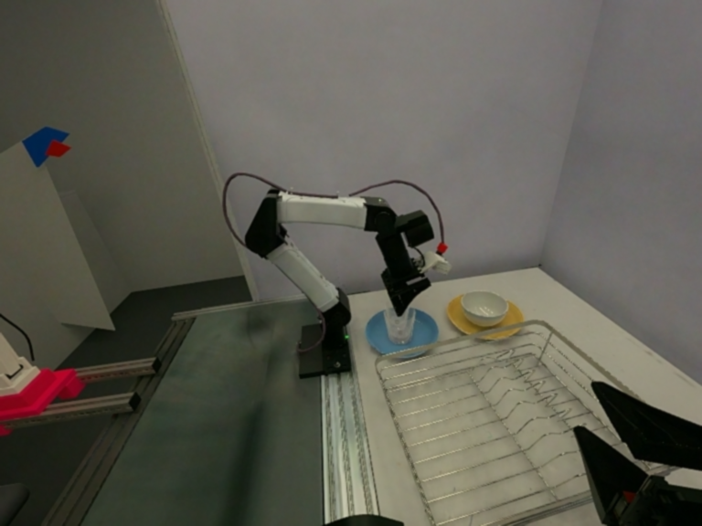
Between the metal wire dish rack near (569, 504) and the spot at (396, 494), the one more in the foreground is the metal wire dish rack near (569, 504).
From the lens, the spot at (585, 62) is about 78.3 centimetres away.
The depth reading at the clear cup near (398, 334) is 77.1 centimetres.
